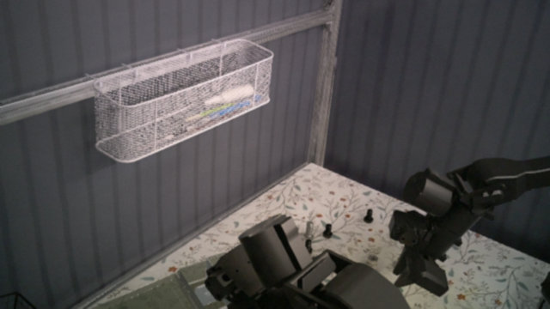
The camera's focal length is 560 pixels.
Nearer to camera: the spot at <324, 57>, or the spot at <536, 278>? The spot at <536, 278>.
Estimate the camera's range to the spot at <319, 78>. 1.59 metres.
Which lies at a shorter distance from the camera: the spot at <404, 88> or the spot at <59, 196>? The spot at <59, 196>.
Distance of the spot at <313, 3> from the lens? 1.44 metres.
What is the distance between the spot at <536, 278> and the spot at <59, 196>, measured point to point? 1.05 metres.
